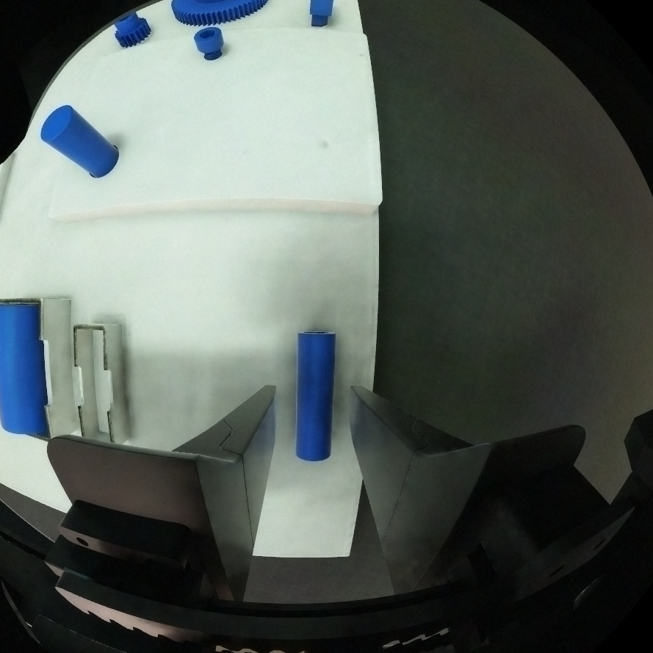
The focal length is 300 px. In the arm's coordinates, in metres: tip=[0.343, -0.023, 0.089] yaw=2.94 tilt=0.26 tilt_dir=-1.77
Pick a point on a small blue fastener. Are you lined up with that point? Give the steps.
Small blue fastener: at (204, 45)
Where the gripper would land: (310, 391)
Error right in the image ≈ -0.048 m
Error up in the image ≈ 0.151 m
Image right, in the arm's axes = (cos(yaw), sin(yaw)) = (cos(2.94), sin(2.94)) = (-0.980, 0.200)
Image up, in the arm's axes = (-sin(yaw), cos(yaw)) = (-0.200, -0.980)
Move = error right · image right + error up · image up = -0.048 · (-0.980, 0.200) + 0.151 · (-0.200, -0.980) = (0.017, -0.158) m
New position = tip + move = (0.343, -0.023) + (0.017, -0.158) = (0.360, -0.181) m
Length of the move = √(0.017² + (-0.158)²) = 0.159 m
Lined up (within 0.02 m)? 0.159 ≥ 0.02, so no
